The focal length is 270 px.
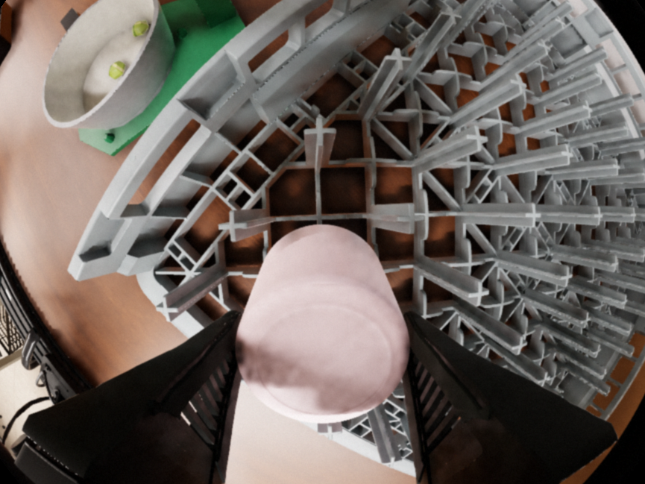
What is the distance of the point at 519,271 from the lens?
165 mm

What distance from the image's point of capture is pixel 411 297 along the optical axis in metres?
0.21

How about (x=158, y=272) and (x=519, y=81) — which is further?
(x=158, y=272)

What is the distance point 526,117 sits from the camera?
197 mm

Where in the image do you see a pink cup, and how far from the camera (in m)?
(304, 291), 0.074 m

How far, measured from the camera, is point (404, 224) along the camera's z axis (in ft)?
0.38

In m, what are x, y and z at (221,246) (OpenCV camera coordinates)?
(-0.075, 0.004, 0.192)

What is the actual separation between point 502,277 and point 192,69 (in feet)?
1.06

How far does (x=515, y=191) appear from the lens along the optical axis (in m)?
0.19

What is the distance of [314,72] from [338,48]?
25 mm

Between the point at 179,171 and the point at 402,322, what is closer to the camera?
the point at 402,322

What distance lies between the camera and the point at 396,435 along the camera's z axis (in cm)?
22.6

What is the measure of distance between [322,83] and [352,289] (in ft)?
0.58

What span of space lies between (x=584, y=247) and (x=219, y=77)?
0.34 m

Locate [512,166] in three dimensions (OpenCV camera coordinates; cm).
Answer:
(14.5, -5.6, 16.5)

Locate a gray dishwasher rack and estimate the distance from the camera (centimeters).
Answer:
(539, 31), 11.8 centimeters

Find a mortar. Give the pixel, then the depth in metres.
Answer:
(86, 89), 0.166 metres

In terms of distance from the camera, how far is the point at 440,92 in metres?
0.19

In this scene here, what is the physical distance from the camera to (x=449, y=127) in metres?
0.19

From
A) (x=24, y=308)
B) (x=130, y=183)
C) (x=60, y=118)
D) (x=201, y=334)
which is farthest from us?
(x=24, y=308)
